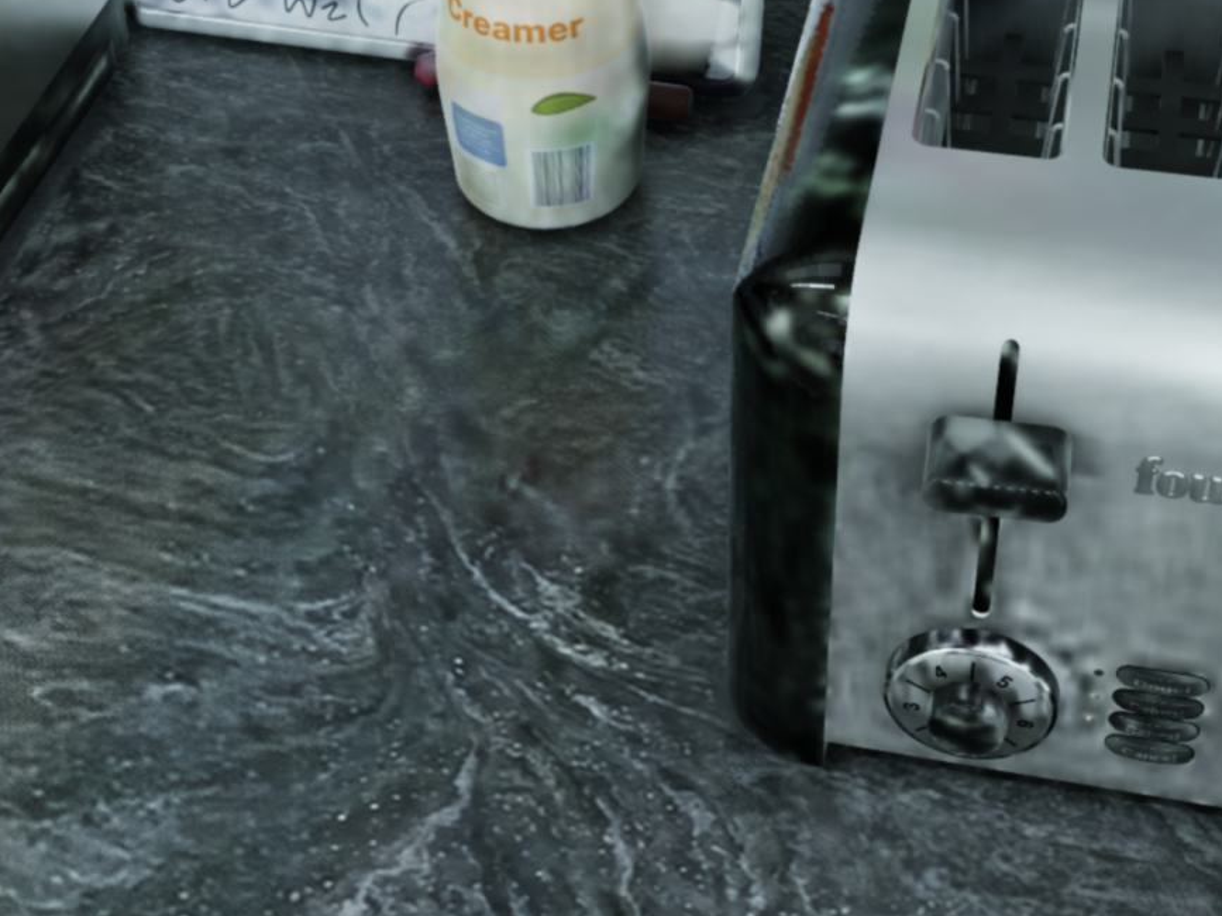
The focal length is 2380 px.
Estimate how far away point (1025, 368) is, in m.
0.601
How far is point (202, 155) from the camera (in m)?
0.957
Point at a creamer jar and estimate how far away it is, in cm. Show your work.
Location: (572, 82)
Endpoints: (435, 64), (649, 51)
Size in pixels = sqrt((649 - 435)^2 + (64 - 51)^2) = 214 px
True size: about 7.9 cm
Depth = focal length * true size / size in pixels = 2380 * 7.9 / 214 = 87.9 cm
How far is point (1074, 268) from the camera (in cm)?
60.3
